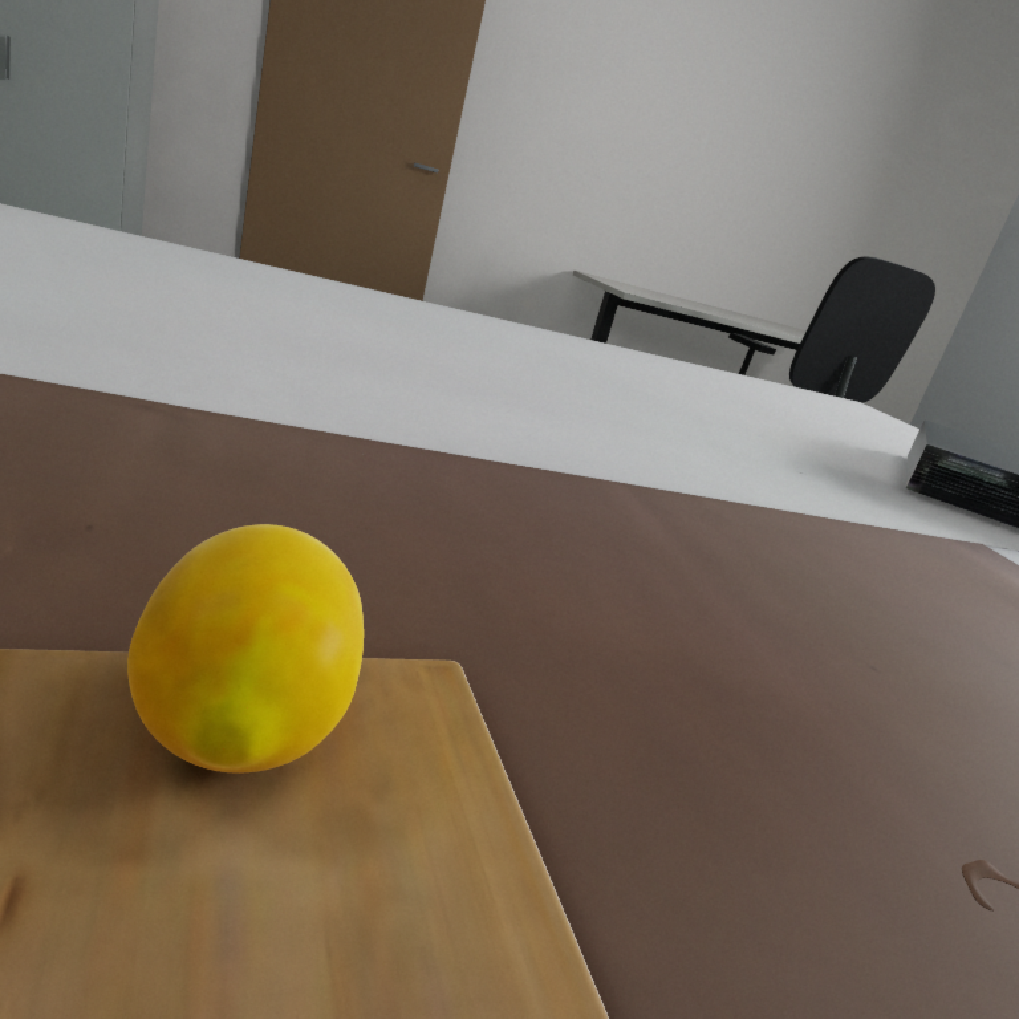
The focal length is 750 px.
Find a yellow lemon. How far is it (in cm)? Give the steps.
Location: (259, 624)
Edges: (193, 764), (308, 534)
Span in the image = √((308 - 193)² + (764 - 534)²) = 257 px
Actual span ≈ 7.2 cm
Distance = focal length × actual span / span in the image = 750 × 7.2 / 257 = 21.0 cm
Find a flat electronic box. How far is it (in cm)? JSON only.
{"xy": [989, 478], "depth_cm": 84.0}
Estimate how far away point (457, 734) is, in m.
0.26
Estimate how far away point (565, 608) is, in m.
0.39
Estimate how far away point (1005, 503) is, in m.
0.84
